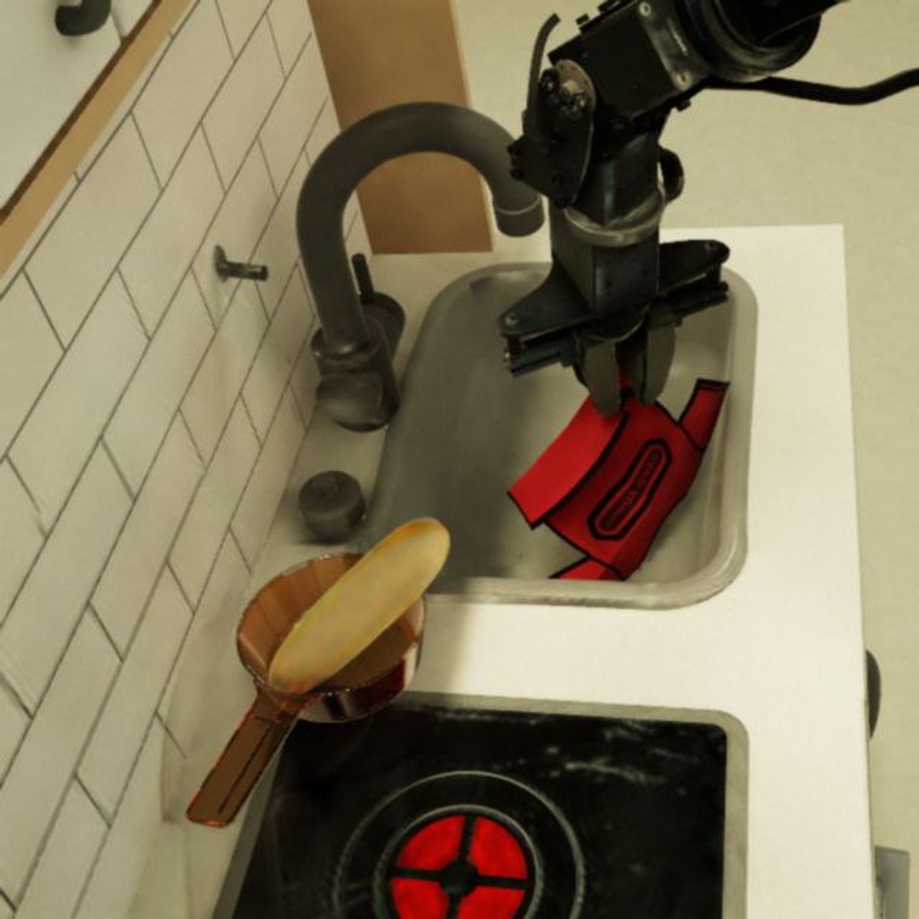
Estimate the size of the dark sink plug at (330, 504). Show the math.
Real span ~ 3.1 cm
Opposite edges: (320, 472), (341, 534)
Apparent span = sqrt((341 - 320)**2 + (534 - 472)**2) = 65 px
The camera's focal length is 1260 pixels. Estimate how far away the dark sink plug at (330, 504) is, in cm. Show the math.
Distance = focal length * real span / apparent span = 1260 * 3.1 / 65 = 60.1 cm
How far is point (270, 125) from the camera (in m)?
0.614
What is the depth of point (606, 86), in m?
0.385
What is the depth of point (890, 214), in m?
1.819
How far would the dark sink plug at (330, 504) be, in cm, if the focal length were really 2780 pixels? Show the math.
Distance = focal length * real span / apparent span = 2780 * 3.1 / 65 = 132.6 cm
